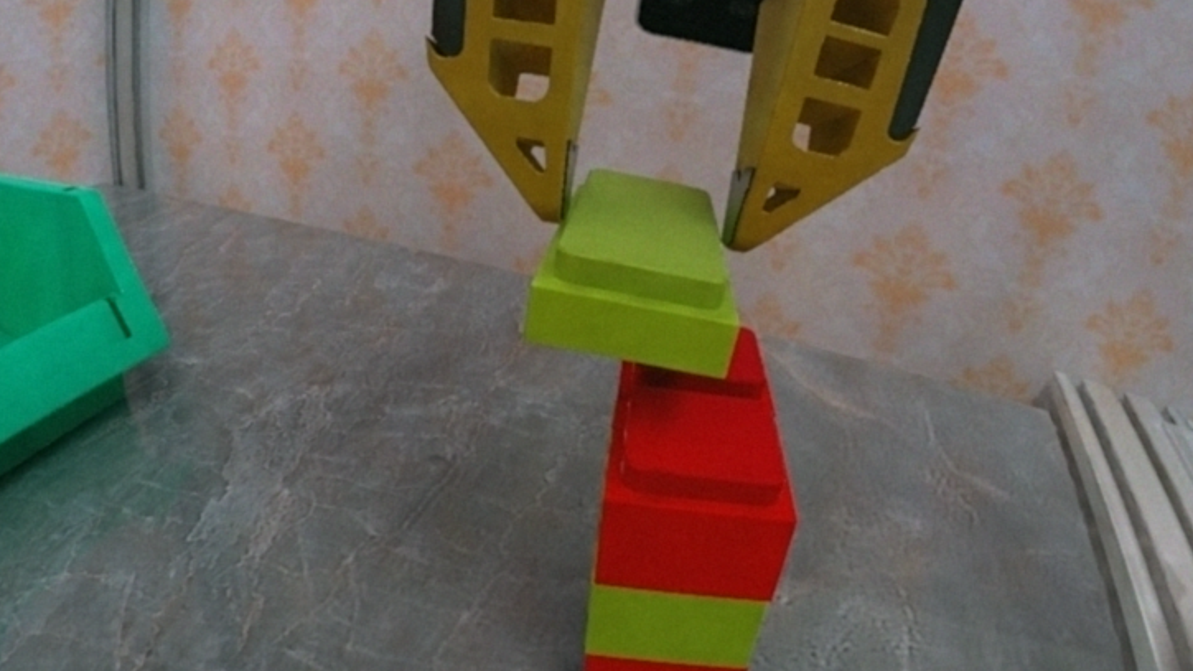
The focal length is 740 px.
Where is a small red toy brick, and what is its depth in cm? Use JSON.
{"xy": [676, 521], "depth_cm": 11.7}
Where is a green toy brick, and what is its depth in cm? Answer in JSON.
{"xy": [674, 640], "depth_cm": 13.1}
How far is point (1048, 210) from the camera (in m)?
0.365
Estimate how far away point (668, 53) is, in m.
0.387
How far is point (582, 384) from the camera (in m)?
0.300
